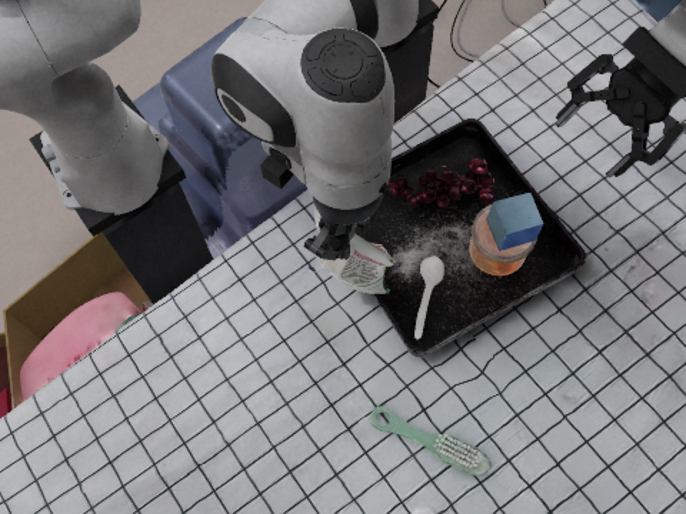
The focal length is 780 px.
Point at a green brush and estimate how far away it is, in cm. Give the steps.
Pixel: (453, 446)
Edge pixels: (373, 411), (489, 469)
Size in pixels = √((489 - 373)² + (469 - 411)²) = 130 px
Actual size ≈ 16.3 cm
Depth = focal length · actual size / size in pixels = 780 · 16.3 / 130 = 97.8 cm
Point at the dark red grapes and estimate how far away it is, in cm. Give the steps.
Pixel: (479, 166)
Edge pixels: (401, 199), (494, 178)
Size in pixels = √((494 - 401)² + (199 - 178)²) = 95 px
Actual size ≈ 13.6 cm
Depth = focal length · actual size / size in pixels = 780 · 13.6 / 95 = 111.7 cm
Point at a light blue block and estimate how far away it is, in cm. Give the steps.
Pixel: (506, 222)
Edge pixels: (490, 228), (538, 214)
Size in pixels = √((538 - 490)² + (228 - 214)²) = 50 px
Actual size ≈ 6.6 cm
Depth = focal length · actual size / size in pixels = 780 · 6.6 / 50 = 103.0 cm
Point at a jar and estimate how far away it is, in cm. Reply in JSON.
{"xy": [485, 264], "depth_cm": 108.2}
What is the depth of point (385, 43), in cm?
126.0
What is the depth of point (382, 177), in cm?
74.7
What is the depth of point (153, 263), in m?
1.351
